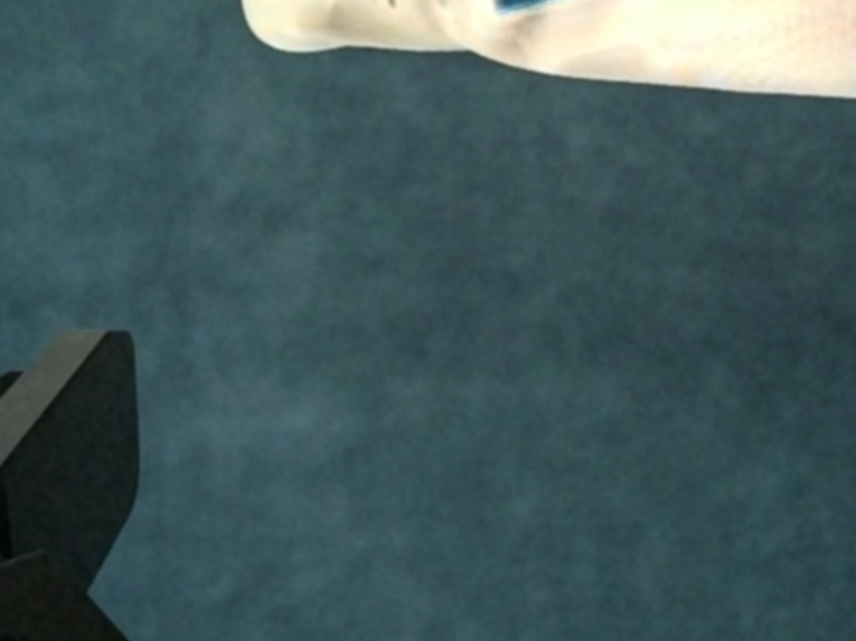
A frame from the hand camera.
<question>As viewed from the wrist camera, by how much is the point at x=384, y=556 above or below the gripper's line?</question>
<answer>down by 0.145 m</answer>
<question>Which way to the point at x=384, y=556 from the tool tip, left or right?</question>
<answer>left</answer>
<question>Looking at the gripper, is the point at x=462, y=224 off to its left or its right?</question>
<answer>left</answer>
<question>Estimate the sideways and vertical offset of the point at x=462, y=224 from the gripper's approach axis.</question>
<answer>left by 0.015 m; down by 0.048 m</answer>
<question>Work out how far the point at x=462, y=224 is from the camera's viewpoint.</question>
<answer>0.377 m</answer>
